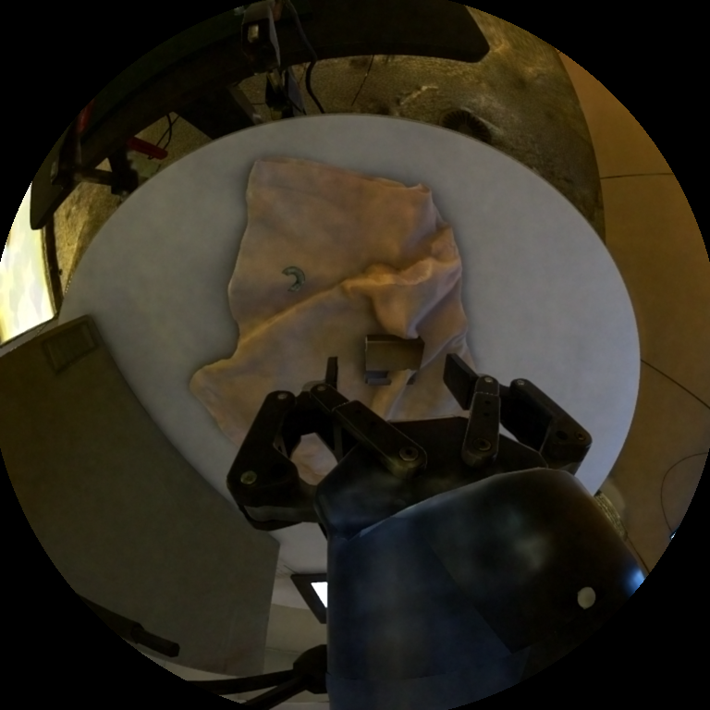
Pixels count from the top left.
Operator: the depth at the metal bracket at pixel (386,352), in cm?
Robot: Approximately 18.3 centimetres
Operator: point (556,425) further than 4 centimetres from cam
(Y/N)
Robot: Y
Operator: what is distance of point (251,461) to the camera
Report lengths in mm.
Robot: Approximately 72 millimetres
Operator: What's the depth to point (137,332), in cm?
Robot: Approximately 19.7 centimetres
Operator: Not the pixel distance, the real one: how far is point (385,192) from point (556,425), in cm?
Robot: Approximately 17.0 centimetres
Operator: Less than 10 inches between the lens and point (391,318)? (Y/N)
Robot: Y
